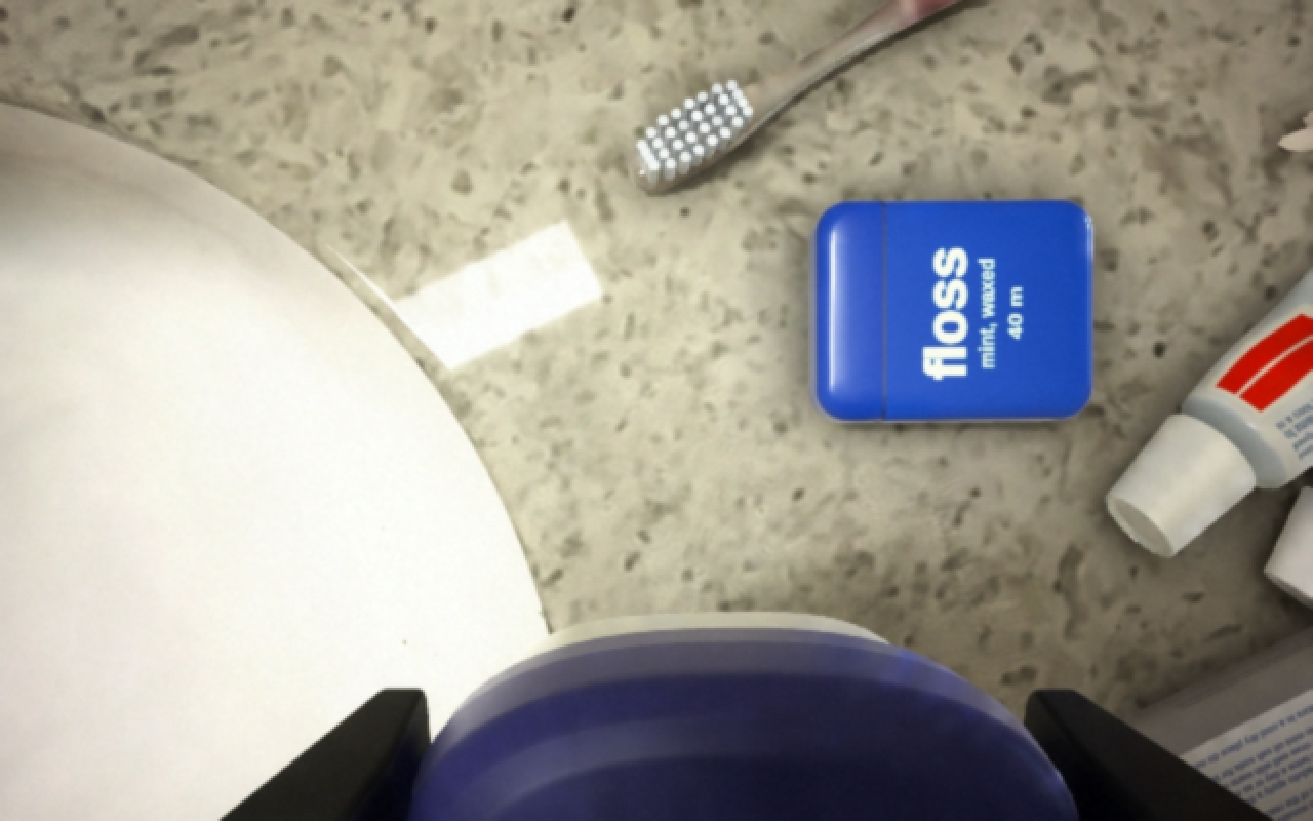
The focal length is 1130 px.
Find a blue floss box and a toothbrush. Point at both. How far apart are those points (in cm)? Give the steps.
Blue floss box: pixel (903, 300), depth ≈ 20.8 cm
Toothbrush: pixel (721, 120), depth ≈ 20.9 cm
Difference in the image plane ≈ 4.8 cm
Depth difference = 20.9 − 20.8 = 0.1 cm
Straight-line distance = √(difference in the image plane² + depth difference²) = √(4.8² + 0.1²) = 4.8 cm
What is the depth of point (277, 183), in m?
0.224
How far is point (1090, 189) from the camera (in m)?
0.225
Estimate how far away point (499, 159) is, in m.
0.225
